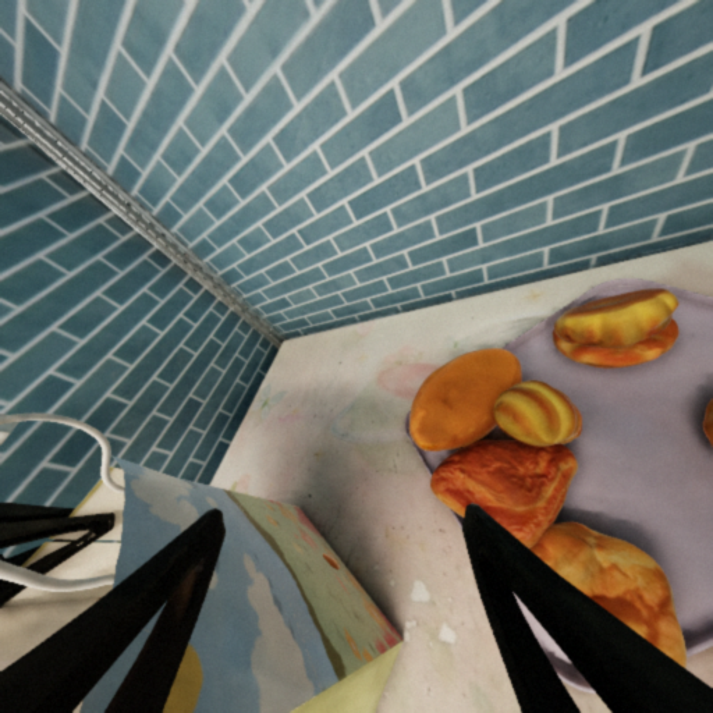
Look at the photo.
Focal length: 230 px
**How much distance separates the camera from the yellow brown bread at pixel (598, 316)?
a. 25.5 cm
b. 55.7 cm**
a

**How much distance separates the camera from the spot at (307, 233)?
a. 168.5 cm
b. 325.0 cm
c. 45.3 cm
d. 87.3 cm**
c

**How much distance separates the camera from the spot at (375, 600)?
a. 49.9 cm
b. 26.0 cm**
b

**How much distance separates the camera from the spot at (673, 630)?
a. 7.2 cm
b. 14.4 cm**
b

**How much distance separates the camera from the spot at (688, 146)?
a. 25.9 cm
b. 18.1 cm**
a

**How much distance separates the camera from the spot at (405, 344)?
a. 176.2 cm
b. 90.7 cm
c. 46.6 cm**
c

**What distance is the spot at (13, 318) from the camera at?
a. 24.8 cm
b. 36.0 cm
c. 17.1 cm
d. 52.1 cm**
b

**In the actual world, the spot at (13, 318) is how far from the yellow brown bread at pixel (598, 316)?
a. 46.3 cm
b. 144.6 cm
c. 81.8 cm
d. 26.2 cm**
c

